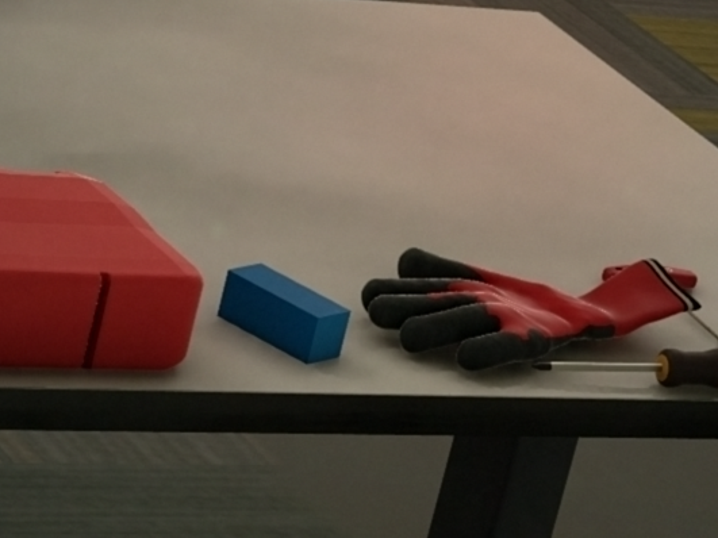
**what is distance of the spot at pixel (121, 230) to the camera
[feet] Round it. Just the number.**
10

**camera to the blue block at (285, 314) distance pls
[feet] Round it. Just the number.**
10

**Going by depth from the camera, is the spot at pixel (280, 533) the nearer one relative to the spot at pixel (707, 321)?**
nope

